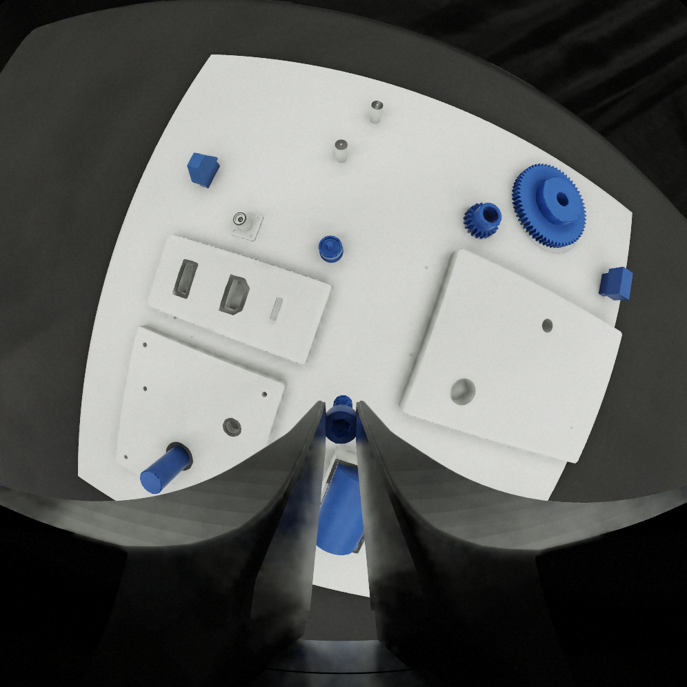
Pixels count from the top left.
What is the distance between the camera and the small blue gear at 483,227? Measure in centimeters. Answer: The depth is 18.3 centimeters.
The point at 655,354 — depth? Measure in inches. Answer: About 8.2 inches from the camera.
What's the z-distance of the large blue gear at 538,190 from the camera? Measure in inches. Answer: I'd say 7.2 inches.
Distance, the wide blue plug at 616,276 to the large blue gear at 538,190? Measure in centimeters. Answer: Looks like 8.6 centimeters.
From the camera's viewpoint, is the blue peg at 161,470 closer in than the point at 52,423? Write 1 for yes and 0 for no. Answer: 1
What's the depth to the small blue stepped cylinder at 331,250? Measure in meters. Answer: Close to 0.185 meters.
